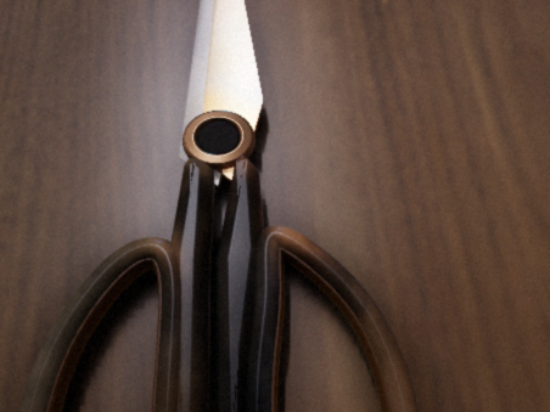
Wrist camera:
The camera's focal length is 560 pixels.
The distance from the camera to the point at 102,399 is fifteen centimetres.
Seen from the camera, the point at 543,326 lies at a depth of fifteen centimetres.
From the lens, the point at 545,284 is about sixteen centimetres away.
